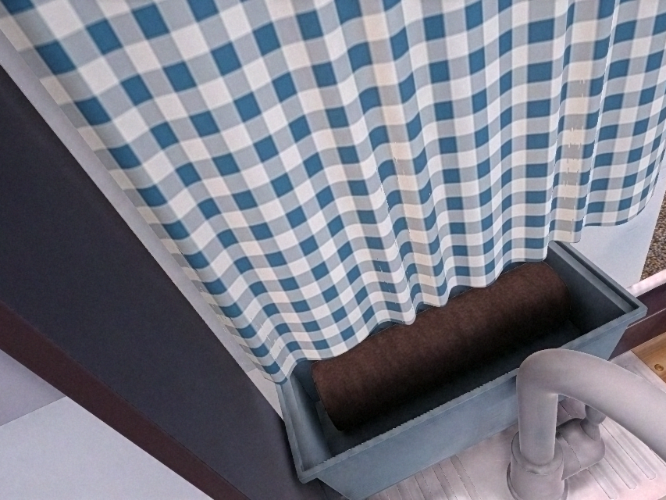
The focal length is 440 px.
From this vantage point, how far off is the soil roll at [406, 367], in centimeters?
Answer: 32.7 centimetres.
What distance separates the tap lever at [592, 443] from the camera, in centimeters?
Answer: 33.4 centimetres.
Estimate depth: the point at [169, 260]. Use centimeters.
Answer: 20.6 centimetres.
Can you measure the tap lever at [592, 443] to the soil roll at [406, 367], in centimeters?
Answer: 16.0 centimetres.
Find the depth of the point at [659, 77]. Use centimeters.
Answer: 21.6 centimetres.
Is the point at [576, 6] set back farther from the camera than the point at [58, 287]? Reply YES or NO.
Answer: YES.
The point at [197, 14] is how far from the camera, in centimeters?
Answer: 14.2 centimetres.
